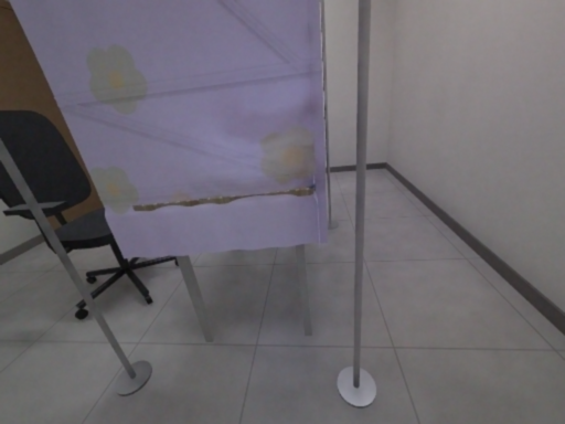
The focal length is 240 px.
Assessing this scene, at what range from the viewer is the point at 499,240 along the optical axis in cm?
134.0

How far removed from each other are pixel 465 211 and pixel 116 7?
6.551ft

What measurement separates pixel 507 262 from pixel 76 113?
1965mm

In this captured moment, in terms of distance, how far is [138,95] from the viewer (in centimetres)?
66.4

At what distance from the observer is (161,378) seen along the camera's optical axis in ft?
3.36

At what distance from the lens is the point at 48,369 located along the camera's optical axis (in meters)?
1.12

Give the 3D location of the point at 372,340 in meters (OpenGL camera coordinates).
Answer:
(0.397, -0.568, -1.071)

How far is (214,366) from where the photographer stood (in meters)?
1.05

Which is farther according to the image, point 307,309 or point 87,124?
point 307,309

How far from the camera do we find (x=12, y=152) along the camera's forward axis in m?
1.24

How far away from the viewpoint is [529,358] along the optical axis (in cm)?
93.3

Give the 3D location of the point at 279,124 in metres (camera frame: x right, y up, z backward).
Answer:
(-0.008, 0.242, -0.670)

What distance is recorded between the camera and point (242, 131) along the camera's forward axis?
0.69m

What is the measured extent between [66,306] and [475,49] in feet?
9.61

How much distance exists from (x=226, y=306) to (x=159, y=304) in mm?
421

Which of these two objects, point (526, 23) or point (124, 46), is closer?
point (124, 46)
